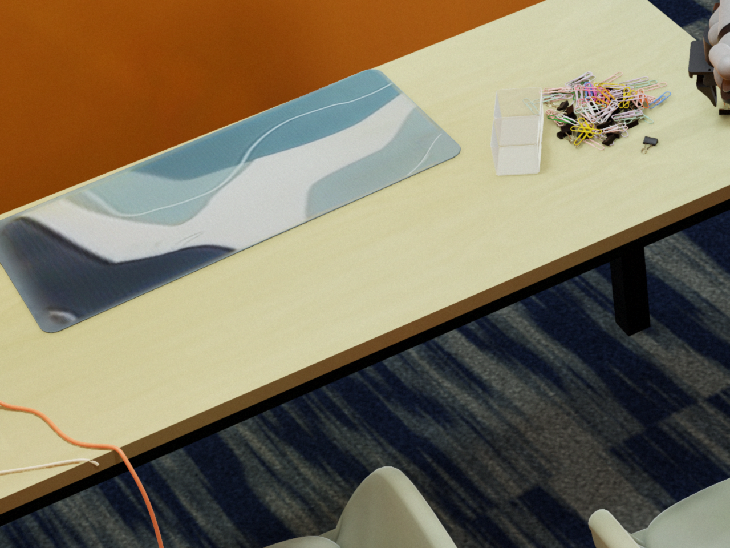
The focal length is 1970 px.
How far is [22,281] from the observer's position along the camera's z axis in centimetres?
290.7

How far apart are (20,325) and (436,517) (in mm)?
692

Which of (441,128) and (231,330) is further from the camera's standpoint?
(441,128)

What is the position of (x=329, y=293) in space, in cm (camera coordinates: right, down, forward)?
(-5.0, 2.8, 278.0)

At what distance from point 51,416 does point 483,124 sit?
2.707ft

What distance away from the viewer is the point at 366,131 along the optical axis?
306.4 cm

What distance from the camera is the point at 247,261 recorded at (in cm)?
286.5

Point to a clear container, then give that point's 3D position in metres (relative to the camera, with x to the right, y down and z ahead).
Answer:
(518,124), at (0.229, -0.224, 2.947)

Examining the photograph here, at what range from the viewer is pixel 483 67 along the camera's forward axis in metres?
3.15

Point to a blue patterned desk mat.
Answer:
(198, 213)

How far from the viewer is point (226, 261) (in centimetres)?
287.2

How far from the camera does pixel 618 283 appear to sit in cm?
365.1

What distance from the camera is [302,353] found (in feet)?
8.83

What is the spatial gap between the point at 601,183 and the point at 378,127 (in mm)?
388

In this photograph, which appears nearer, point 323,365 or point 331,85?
point 323,365

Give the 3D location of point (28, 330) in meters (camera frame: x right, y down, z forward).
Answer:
(-0.482, 0.081, 2.821)

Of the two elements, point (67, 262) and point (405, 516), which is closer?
point (405, 516)

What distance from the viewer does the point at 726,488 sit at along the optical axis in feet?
9.10

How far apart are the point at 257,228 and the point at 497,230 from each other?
360 mm
